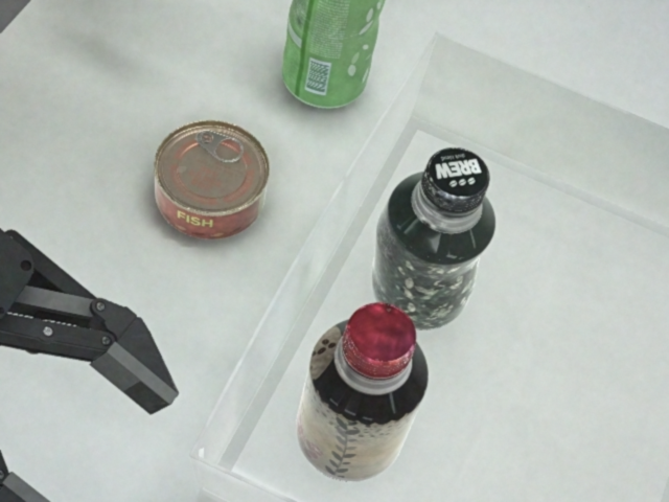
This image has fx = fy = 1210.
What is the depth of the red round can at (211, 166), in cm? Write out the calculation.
Physical size ≈ 8.2 cm
Opposite edges: (211, 120), (211, 239)
Size in pixels = 239 - 120 = 119 px
Distance from the camera = focal length · physical size / size in pixels = 1210 · 8.2 / 119 = 83.4 cm
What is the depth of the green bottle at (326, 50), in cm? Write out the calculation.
Physical size ≈ 6.1 cm
Opposite edges: (285, 45), (371, 56)
Size in pixels = √((371 - 285)² + (56 - 45)²) = 87 px
Distance from the camera = focal length · physical size / size in pixels = 1210 · 6.1 / 87 = 84.8 cm
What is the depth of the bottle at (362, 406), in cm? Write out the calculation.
Physical size ≈ 6.2 cm
Opposite edges: (304, 387), (412, 422)
Size in pixels = √((412 - 304)² + (422 - 387)²) = 114 px
Distance from the camera = focal length · physical size / size in pixels = 1210 · 6.2 / 114 = 65.8 cm
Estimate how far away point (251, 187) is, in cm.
78.9
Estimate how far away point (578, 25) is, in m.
0.943
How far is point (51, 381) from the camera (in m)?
0.731
